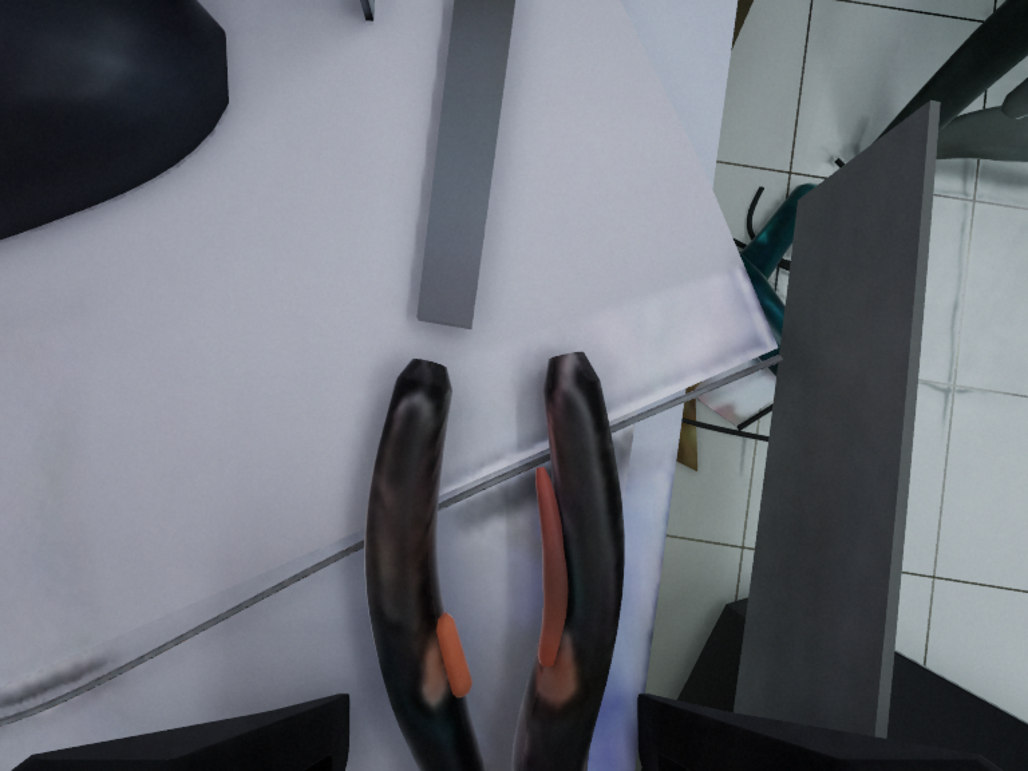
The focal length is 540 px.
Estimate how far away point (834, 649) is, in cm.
10.4
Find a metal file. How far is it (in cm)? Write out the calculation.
Location: (477, 86)
Edges: (435, 157), (493, 165)
Span in the image = √((493 − 435)² + (165 − 157)²) = 59 px
True span ≈ 1.4 cm
Distance = focal length × true span / span in the image = 540 × 1.4 / 59 = 12.8 cm
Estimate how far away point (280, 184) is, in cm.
13.5
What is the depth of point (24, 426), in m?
0.132
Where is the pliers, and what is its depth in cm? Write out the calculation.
Location: (581, 566)
Edges: (542, 560), (623, 567)
Span in the image = √((623 − 542)² + (567 − 560)²) = 81 px
True span ≈ 1.7 cm
Distance = focal length × true span / span in the image = 540 × 1.7 / 81 = 11.3 cm
